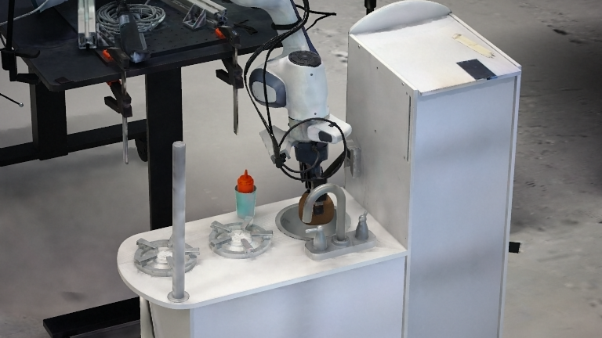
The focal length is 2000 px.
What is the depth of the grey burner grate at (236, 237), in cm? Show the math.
Actual size ≈ 13.5 cm
Edges: (209, 237), (272, 237)
Apparent size = 272 - 209 = 63 px
Distance from the camera = focal length · actual size / apparent size = 2000 · 13.5 / 63 = 428.6 cm
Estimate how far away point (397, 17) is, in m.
4.314
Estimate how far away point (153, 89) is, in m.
4.413
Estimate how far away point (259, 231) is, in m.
4.245
